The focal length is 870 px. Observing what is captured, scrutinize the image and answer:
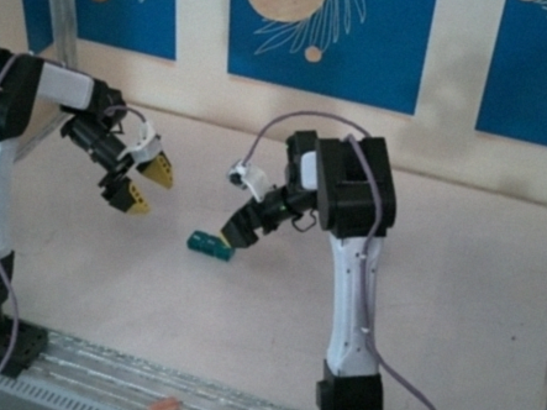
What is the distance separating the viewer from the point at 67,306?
58.43 inches

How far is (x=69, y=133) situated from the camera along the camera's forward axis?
1.50m

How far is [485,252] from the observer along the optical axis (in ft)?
5.49

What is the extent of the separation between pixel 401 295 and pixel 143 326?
1.515 feet

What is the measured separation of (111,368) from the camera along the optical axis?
1.37m

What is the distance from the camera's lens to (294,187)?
4.533ft

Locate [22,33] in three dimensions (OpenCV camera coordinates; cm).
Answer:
(-53.8, -36.7, 185.3)

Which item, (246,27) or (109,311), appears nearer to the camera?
(109,311)

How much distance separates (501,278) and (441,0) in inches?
21.02

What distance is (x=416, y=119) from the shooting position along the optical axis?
181.8cm

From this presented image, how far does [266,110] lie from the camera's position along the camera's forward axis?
6.355 feet

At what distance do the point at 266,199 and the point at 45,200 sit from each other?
0.51 meters

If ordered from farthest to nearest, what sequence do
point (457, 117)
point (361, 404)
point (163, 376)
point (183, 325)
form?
point (457, 117) > point (183, 325) > point (163, 376) > point (361, 404)

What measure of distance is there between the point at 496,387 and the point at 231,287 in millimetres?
481

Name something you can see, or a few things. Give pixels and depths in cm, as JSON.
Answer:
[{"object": "teal pill organizer", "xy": [193, 243], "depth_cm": 159.9}]

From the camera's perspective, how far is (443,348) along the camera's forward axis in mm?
1459

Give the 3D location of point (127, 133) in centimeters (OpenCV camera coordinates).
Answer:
(-32.7, -15.9, 193.9)

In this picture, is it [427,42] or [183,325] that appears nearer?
[183,325]
